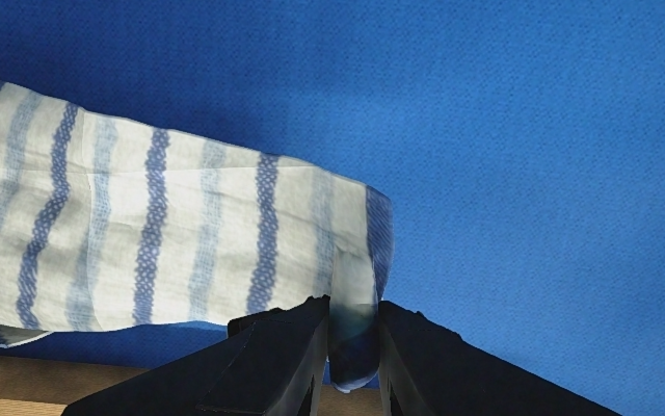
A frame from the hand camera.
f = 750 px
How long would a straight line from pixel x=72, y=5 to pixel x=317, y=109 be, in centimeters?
8.4 cm
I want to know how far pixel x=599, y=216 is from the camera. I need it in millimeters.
250 mm
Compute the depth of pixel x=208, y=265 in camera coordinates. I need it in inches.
7.2 in
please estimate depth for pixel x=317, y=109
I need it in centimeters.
24.4 cm
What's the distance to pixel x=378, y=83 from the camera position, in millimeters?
238 mm
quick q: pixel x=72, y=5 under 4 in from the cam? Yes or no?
no
